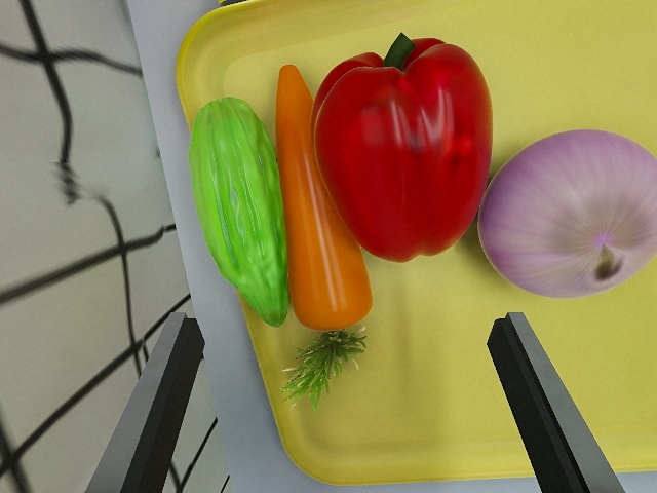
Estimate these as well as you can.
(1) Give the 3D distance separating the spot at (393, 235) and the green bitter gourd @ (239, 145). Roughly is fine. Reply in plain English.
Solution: Estimated: 9 cm.
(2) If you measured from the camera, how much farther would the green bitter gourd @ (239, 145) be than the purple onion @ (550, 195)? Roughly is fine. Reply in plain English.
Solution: Estimated 3 cm.
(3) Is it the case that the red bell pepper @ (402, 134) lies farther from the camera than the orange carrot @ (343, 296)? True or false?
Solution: False.
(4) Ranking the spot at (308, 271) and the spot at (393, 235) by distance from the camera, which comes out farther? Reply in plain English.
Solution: The spot at (308, 271), I'd say.
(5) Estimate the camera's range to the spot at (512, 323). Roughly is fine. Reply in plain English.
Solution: The camera is 10 cm from the spot at (512, 323).
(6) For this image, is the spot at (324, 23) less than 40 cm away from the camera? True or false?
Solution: True.
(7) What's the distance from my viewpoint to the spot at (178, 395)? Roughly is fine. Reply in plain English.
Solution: 9 cm.
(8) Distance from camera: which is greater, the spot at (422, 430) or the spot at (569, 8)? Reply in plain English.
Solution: The spot at (422, 430) lies farther out.
